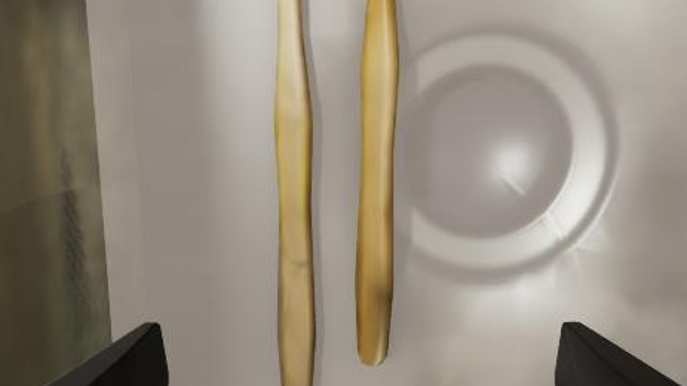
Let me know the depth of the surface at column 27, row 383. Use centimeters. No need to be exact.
~20 cm.
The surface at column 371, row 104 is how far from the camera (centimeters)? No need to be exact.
~20 cm.
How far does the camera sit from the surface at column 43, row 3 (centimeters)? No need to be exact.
~19 cm.
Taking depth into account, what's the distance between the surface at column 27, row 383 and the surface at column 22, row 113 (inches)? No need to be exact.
~3 in.
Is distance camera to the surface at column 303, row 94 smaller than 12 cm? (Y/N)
N.
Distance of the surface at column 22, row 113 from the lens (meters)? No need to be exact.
~0.19 m.
